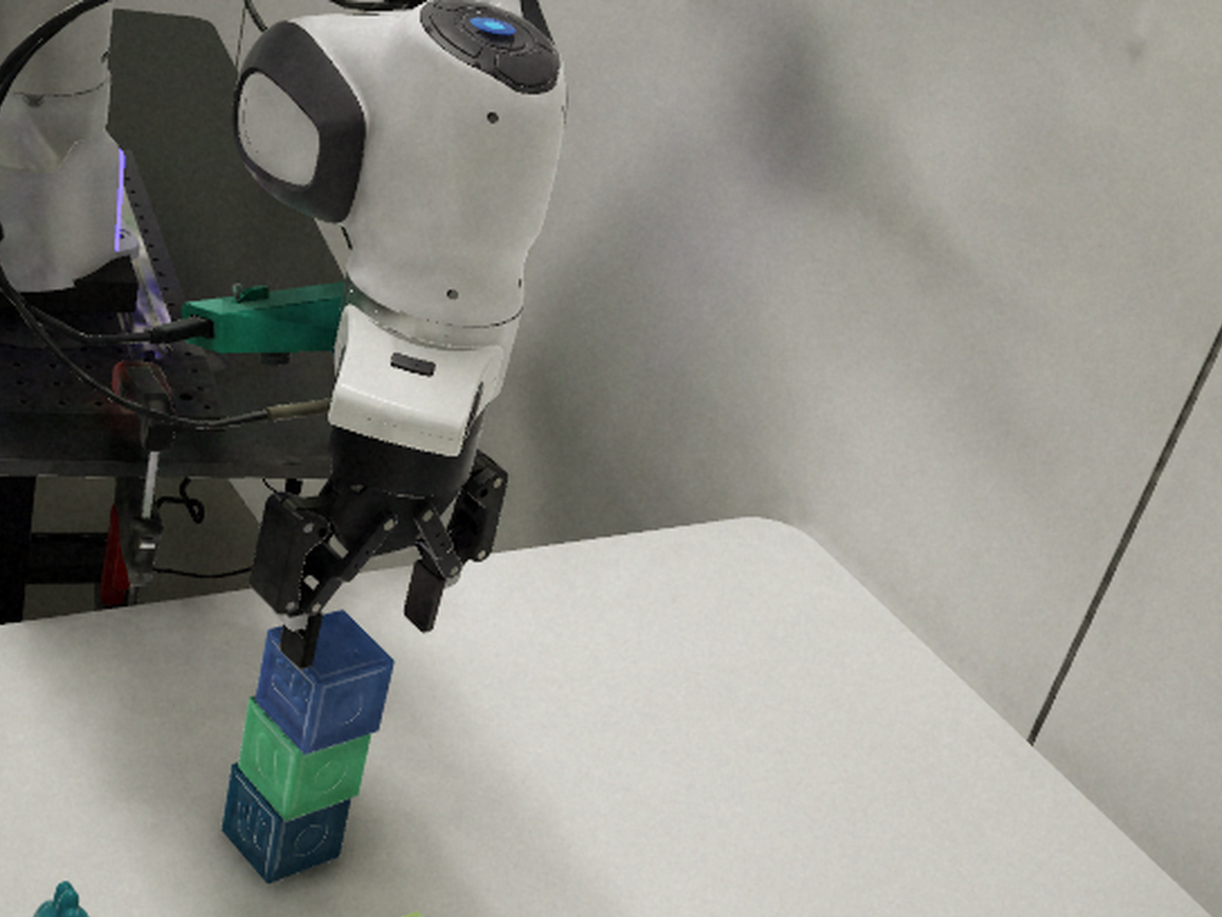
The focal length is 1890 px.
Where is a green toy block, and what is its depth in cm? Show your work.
Location: (317, 785)
Endpoints: (240, 747), (359, 786)
Span in pixels = √((359 - 240)² + (786 - 747)²) = 125 px
True span ≈ 7.4 cm
Distance from the camera = focal length × true span / span in pixels = 1890 × 7.4 / 125 = 111.9 cm
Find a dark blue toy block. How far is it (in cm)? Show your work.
Location: (320, 841)
Endpoints: (225, 814), (341, 851)
Span in pixels = √((341 - 225)² + (851 - 814)²) = 122 px
True span ≈ 7.4 cm
Distance from the camera = focal length × true span / span in pixels = 1890 × 7.4 / 122 = 114.6 cm
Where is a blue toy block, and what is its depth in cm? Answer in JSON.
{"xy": [333, 697], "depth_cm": 106.0}
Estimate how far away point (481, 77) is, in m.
0.830
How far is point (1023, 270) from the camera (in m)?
1.381
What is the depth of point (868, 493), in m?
1.549
